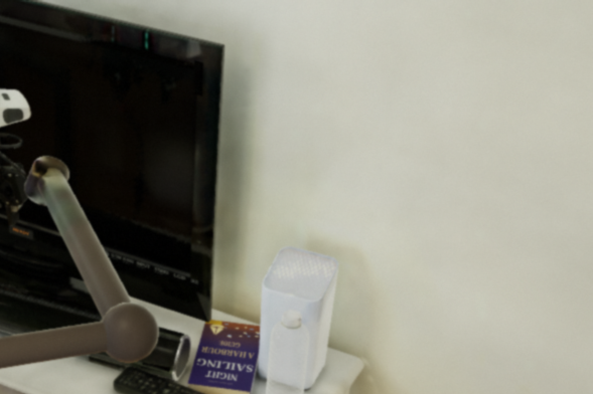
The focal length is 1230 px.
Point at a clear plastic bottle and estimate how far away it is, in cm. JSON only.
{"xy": [284, 374], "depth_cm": 192.5}
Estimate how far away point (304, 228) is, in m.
2.10
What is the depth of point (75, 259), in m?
1.15
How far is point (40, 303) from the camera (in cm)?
210.3
